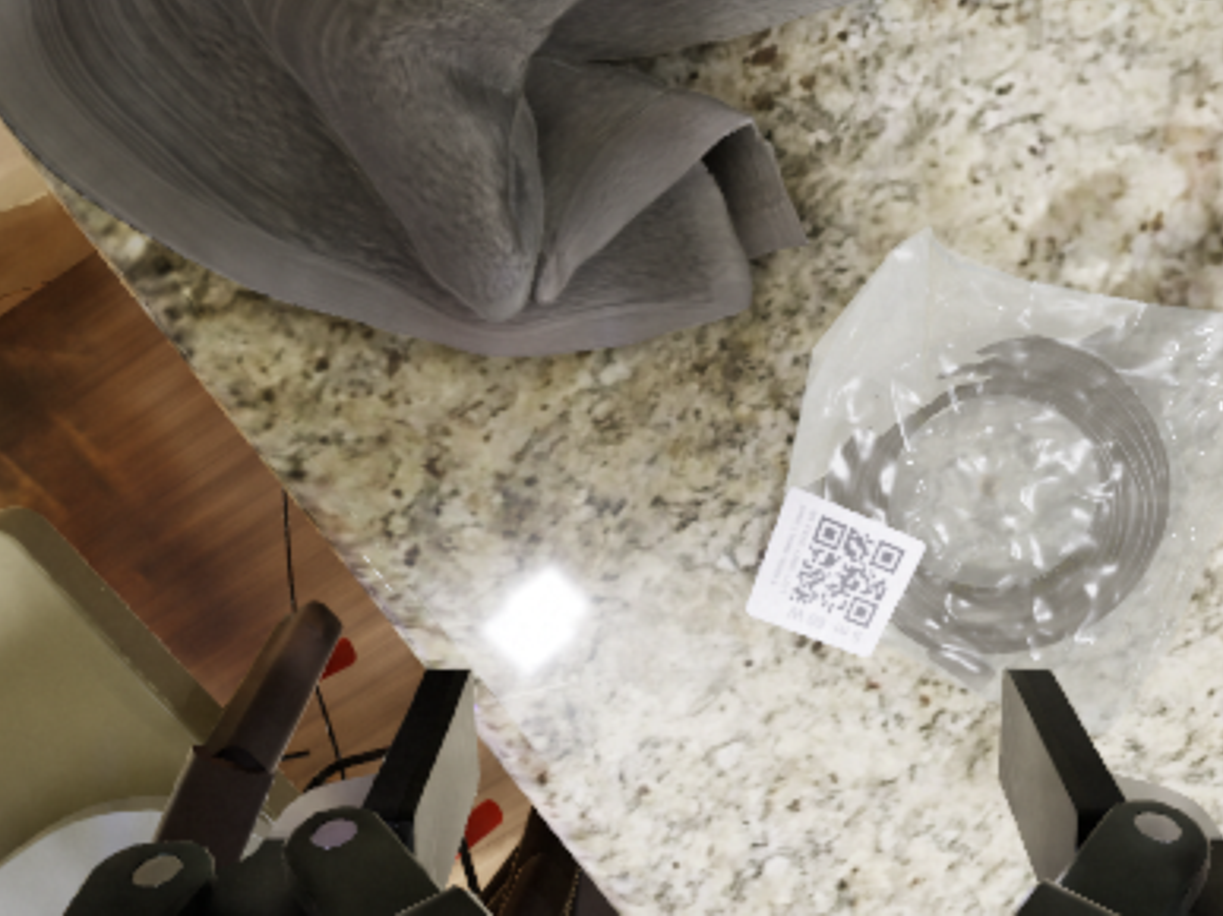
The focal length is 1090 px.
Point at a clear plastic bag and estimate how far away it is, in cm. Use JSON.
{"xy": [965, 554], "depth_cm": 40.8}
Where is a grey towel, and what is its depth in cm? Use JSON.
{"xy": [292, 52], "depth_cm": 29.8}
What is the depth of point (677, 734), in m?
0.438
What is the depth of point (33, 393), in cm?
127.2
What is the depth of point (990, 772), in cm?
44.6
